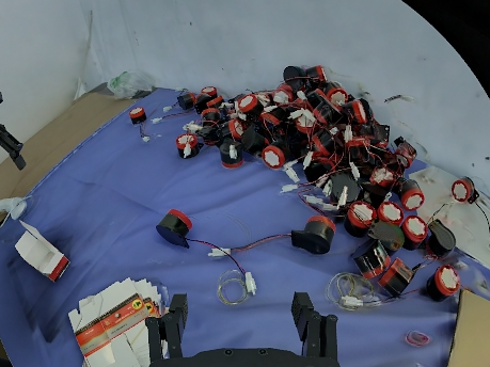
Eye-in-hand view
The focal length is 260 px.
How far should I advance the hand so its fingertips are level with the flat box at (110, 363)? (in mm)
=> 77 millimeters
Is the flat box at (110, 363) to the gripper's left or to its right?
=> left
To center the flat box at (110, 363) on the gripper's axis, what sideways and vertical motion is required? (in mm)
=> left by 177 millimeters, down by 208 millimeters
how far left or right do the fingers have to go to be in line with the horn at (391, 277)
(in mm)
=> right by 242 millimeters
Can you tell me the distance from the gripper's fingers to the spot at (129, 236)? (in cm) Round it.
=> 38 centimeters
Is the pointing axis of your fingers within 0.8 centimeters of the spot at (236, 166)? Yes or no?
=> no
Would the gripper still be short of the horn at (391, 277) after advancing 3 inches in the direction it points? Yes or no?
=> yes
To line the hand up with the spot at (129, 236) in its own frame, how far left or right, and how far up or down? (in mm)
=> left by 199 millimeters, down by 101 millimeters
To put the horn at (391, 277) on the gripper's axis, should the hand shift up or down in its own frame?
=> down
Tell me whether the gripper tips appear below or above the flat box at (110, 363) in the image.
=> above
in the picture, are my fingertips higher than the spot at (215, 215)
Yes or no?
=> no
